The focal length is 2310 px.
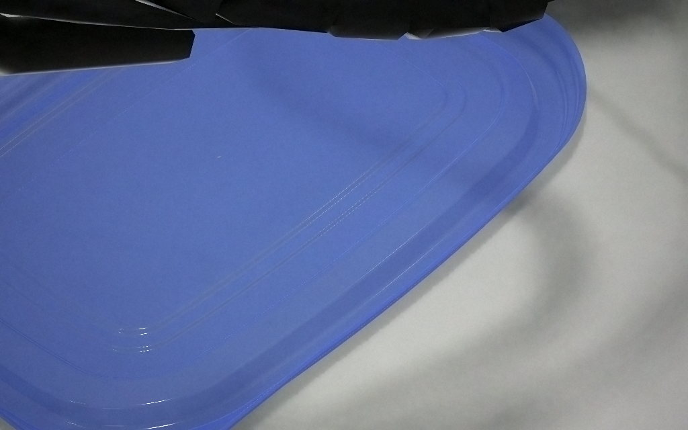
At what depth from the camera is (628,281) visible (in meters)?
0.476

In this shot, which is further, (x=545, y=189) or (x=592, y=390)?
(x=545, y=189)

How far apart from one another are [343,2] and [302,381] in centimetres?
20.1

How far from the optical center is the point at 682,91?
51.8 centimetres

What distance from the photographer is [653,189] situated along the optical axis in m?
0.495

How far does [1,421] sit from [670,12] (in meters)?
0.186

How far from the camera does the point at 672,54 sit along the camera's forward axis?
20.77 inches

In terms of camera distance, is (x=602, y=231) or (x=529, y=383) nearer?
(x=529, y=383)

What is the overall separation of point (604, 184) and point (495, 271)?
0.035 meters

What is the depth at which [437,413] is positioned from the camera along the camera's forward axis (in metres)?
0.454

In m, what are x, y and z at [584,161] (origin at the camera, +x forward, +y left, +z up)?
(0.504, -0.052, 0.012)

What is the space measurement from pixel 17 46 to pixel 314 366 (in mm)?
190

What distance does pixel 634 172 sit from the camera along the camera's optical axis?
1.640 ft

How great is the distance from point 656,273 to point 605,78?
63mm

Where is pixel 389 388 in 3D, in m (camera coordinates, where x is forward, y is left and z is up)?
(0.460, -0.009, -0.034)

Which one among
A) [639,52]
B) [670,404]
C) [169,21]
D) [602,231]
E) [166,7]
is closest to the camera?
[166,7]

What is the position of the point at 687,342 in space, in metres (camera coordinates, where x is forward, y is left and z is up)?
(0.462, -0.069, -0.025)

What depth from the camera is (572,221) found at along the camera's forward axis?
490 mm

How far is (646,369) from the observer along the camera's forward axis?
0.458 m

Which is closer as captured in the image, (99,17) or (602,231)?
(99,17)

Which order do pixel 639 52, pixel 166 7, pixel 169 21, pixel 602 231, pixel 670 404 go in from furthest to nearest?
pixel 639 52 → pixel 602 231 → pixel 670 404 → pixel 169 21 → pixel 166 7

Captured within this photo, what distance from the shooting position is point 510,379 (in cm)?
45.9
